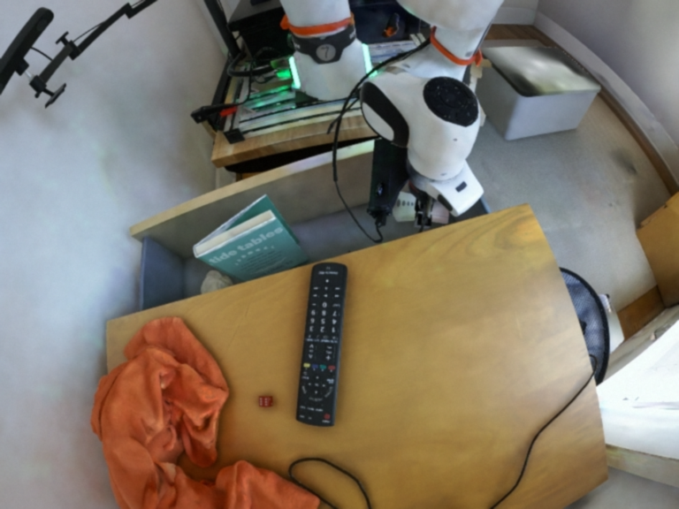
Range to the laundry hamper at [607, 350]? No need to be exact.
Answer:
57 cm
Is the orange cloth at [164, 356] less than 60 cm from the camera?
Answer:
yes
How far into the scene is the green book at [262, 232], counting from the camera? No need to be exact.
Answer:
48 cm
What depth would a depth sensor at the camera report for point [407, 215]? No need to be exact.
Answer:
60 cm
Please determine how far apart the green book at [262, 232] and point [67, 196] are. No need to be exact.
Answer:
49 cm
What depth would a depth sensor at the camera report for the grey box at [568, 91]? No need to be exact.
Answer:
98 cm
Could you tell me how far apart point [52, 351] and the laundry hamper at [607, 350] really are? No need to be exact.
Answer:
133 cm
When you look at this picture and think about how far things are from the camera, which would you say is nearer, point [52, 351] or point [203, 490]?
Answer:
point [203, 490]
